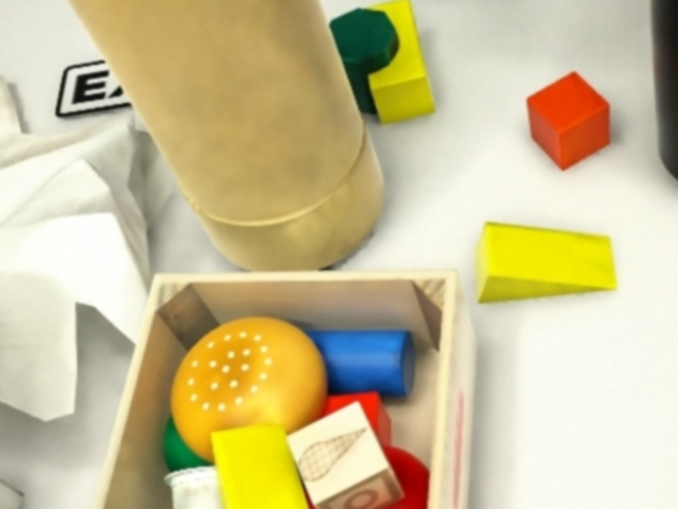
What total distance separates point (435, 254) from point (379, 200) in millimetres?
40

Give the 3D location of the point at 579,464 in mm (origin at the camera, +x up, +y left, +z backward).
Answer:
(-86, -99, -399)

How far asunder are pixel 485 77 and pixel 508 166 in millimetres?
63

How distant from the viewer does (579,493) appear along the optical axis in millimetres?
392

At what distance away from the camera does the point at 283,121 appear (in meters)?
0.40

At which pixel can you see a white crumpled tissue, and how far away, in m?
(82, 212), 0.478 m

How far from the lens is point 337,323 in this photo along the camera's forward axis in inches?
17.03

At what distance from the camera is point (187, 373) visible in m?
0.41

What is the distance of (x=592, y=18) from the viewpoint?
532 millimetres

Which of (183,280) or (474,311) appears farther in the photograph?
(474,311)

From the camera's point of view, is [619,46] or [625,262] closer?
[625,262]

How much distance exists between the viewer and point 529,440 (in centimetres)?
41.0

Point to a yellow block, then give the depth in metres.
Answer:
(409, 77), 0.498 metres

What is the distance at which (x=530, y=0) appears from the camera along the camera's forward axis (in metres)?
0.55

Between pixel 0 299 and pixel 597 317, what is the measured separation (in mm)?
266

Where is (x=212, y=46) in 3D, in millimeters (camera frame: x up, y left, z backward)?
(75, 46, -358)

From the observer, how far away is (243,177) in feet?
1.37

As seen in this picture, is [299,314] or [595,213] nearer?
[299,314]

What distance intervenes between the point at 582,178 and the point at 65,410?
261 mm
